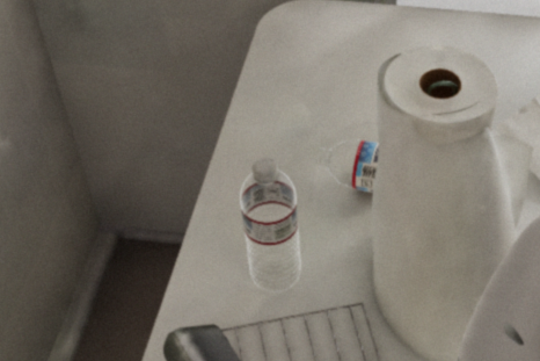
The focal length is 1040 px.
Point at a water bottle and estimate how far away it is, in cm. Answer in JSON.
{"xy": [263, 216], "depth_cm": 116.3}
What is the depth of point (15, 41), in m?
1.80
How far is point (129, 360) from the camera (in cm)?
212.6
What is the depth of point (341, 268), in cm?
130.0
